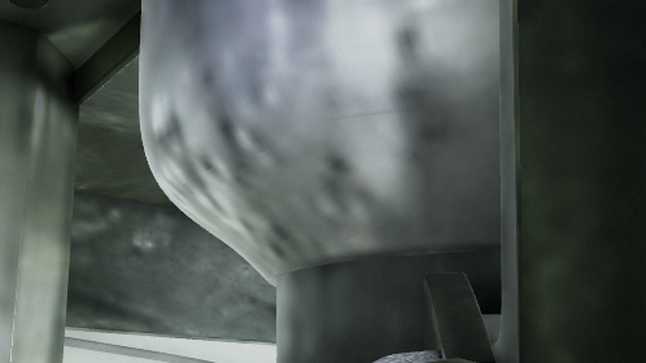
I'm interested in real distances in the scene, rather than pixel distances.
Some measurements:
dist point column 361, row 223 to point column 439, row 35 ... 1.7 in
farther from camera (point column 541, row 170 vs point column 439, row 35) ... Point column 439, row 35
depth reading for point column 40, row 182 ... 16.4 in
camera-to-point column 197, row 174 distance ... 7.4 in
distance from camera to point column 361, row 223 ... 6.9 in
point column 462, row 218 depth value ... 6.6 in
